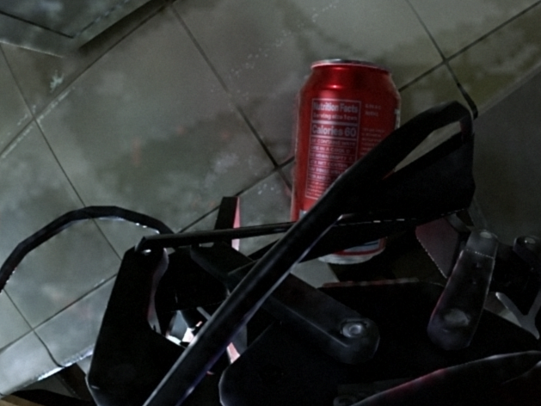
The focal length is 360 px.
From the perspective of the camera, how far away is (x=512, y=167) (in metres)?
0.76

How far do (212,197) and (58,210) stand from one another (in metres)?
0.14

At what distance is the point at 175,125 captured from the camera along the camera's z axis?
0.855ft

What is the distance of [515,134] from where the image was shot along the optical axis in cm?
66.9

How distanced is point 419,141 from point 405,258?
128.6 cm

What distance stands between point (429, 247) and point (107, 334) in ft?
0.44

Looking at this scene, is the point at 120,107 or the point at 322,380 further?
the point at 120,107

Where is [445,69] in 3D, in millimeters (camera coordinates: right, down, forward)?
(136, -103, 245)

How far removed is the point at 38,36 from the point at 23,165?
0.456 feet

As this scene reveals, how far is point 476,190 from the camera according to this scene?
3.516 feet

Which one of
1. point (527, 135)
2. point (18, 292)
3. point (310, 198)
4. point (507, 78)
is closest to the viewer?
point (310, 198)

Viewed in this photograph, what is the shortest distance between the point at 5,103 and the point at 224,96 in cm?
20.8

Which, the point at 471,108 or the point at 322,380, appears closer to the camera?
the point at 322,380

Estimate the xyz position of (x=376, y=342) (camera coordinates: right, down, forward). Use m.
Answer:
(0.023, 0.030, 0.072)

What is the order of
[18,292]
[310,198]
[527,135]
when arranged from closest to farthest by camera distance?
[310,198]
[18,292]
[527,135]

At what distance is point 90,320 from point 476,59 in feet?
1.34

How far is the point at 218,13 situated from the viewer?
0.792 ft

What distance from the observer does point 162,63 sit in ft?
0.82

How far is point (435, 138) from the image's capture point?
25.4 cm

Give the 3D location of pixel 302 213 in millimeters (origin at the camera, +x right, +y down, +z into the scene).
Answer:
(19, 7, 219)

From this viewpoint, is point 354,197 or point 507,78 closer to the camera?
point 354,197

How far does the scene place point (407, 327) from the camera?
0.272 feet

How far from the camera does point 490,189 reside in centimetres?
96.1
